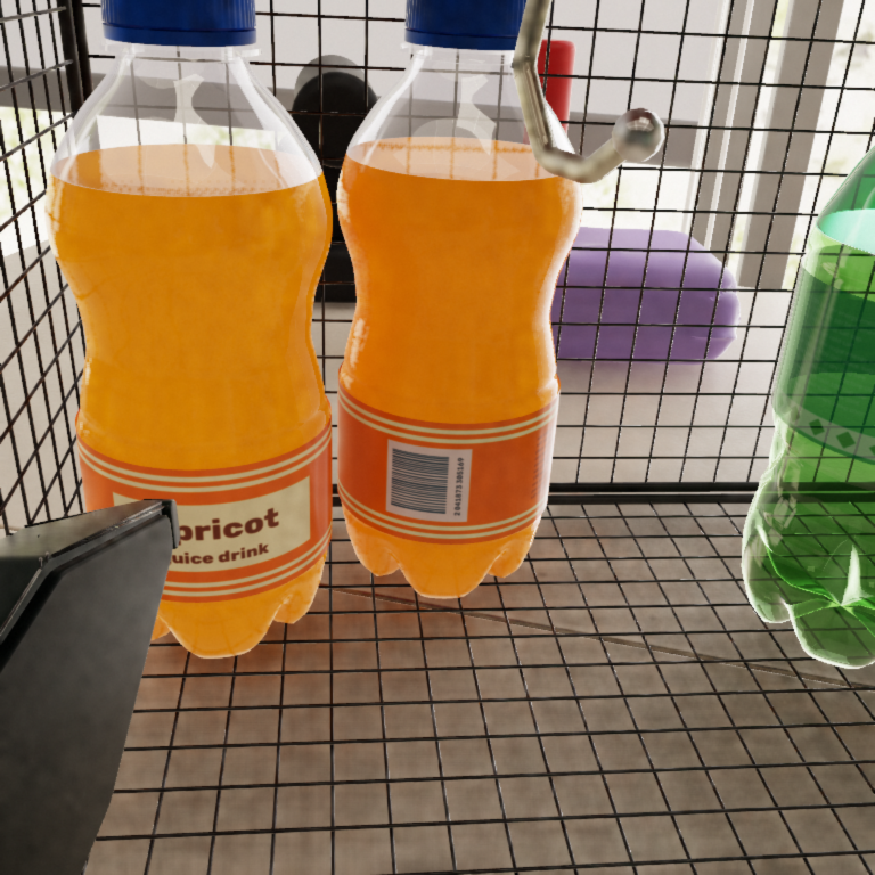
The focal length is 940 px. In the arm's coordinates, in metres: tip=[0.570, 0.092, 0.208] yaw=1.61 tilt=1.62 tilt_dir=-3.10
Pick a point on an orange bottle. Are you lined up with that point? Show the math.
Orange bottle: at (467, 313)
Going straight down, the gripper lands: below the image
Gap right in the image ~ -0.004 m
Gap up in the image ~ 0.131 m
Image right, in the arm's axes = (cos(yaw), sin(yaw)) = (cos(1.61), sin(1.61)) = (-0.039, 0.999)
Image up, in the arm's axes = (-sin(yaw), cos(yaw)) = (-0.999, -0.039)
Move = gap right * image right + gap up * image up = -0.004 * (-0.039, 0.999) + 0.131 * (-0.999, -0.039) = (-0.131, -0.009) m
Goal = tip + move = (0.570, 0.092) + (-0.131, -0.009) = (0.439, 0.083) m
Distance to move = sqrt((-0.131)**2 + (-0.009)**2) = 0.131 m
Lined up (within 0.02 m)? 0.131 >= 0.02, so no
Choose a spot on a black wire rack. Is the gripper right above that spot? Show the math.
Black wire rack: at (647, 499)
Going straight down, the gripper lands: below the image
Gap right in the image ~ 0.067 m
Gap up in the image ~ 0.204 m
Image right, in the arm's axes = (cos(yaw), sin(yaw)) = (cos(1.61), sin(1.61)) = (-0.039, 0.999)
Image up, in the arm's axes = (-sin(yaw), cos(yaw)) = (-0.999, -0.039)
Move = gap right * image right + gap up * image up = 0.067 * (-0.039, 0.999) + 0.204 * (-0.999, -0.039) = (-0.206, 0.059) m
Goal = tip + move = (0.570, 0.092) + (-0.206, 0.059) = (0.364, 0.151) m
Distance to move = sqrt((-0.206)**2 + 0.059**2) = 0.214 m
Lined up (within 0.02 m)? 0.214 >= 0.02, so no
